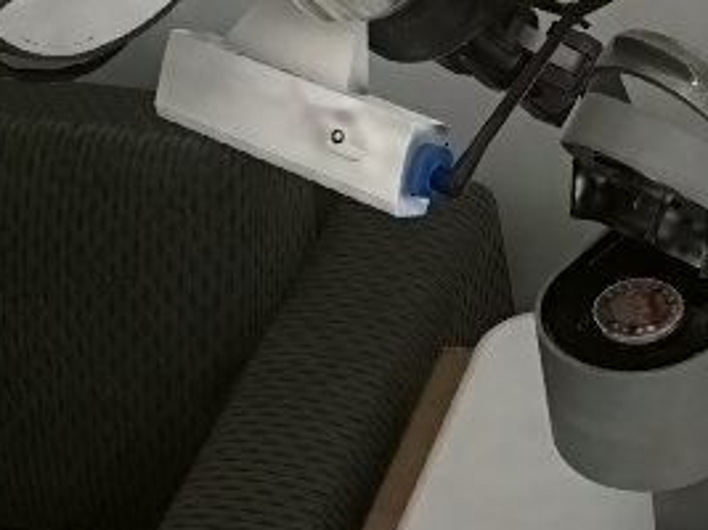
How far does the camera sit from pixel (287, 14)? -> approx. 0.94 metres
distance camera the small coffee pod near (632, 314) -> approx. 1.20 metres
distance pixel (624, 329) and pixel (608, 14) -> approx. 0.59 metres
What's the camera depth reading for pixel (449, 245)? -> approx. 1.80 metres
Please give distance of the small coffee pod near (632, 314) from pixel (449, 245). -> approx. 0.61 metres
